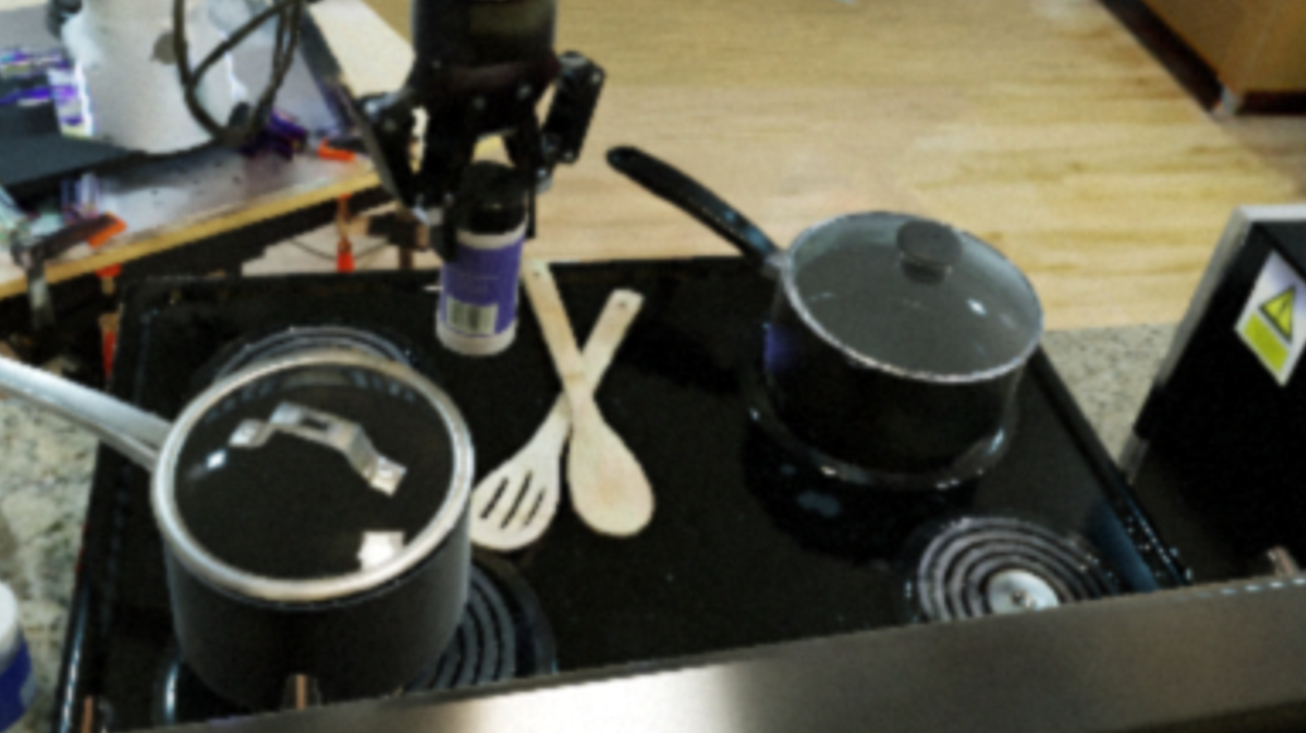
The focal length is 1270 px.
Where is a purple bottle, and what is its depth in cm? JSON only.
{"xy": [475, 308], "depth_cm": 71.8}
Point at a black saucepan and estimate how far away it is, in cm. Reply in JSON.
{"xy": [973, 414], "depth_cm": 96.2}
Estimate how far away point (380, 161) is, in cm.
64.6
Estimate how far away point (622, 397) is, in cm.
101.0
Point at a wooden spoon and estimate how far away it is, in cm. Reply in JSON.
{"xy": [618, 502], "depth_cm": 90.9}
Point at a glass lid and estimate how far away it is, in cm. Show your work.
Position in the image: (284, 516)
Edge pixels: (153, 475), (473, 475)
Size in the image = 473 - 153 = 320 px
True size ~ 17.7 cm
Depth = focal length * true size / size in the image = 1270 * 17.7 / 320 = 70.2 cm
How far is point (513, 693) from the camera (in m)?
0.47
